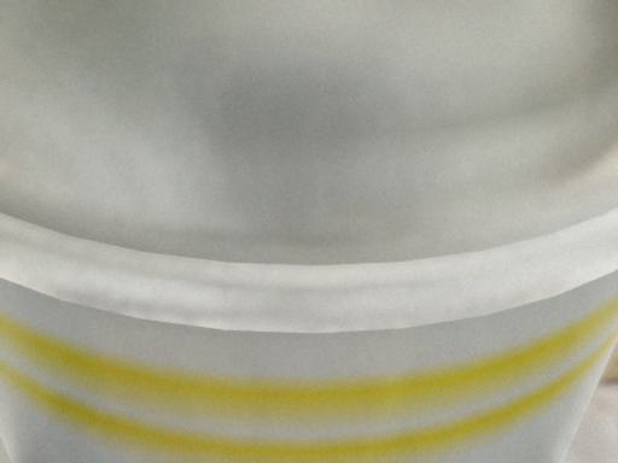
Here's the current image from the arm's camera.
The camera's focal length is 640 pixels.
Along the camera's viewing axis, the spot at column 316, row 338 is 3.2 cm out.
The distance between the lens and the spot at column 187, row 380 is 3.5 cm.
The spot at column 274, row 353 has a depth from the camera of 3.3 cm.
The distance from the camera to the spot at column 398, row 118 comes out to 3.2 cm.
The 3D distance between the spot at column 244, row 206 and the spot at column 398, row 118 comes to 0.9 cm.
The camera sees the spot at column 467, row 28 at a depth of 3.3 cm.
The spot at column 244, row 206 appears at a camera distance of 3.3 cm.
